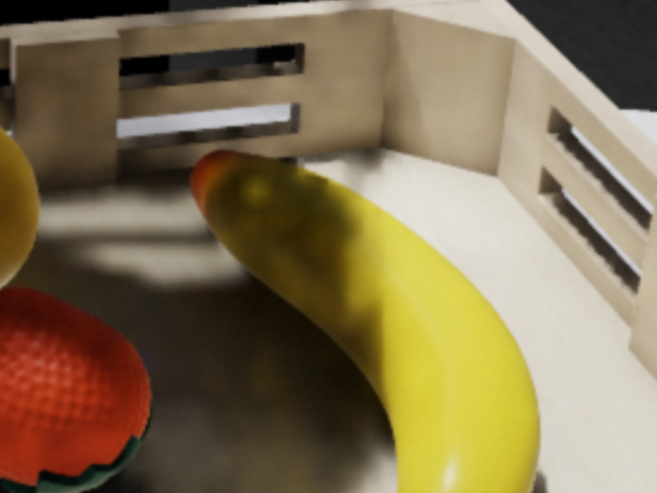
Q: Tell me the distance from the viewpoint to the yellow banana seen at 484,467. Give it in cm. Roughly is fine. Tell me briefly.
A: I'd say 46 cm.
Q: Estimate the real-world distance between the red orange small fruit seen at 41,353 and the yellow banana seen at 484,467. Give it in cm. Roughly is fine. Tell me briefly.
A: I get 10 cm.
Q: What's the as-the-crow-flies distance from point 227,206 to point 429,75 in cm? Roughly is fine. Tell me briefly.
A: Roughly 10 cm.
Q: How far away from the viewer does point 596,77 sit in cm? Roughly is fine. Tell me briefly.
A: Roughly 237 cm.
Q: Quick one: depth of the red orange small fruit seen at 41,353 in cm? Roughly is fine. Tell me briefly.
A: The camera is 46 cm from the red orange small fruit seen at 41,353.
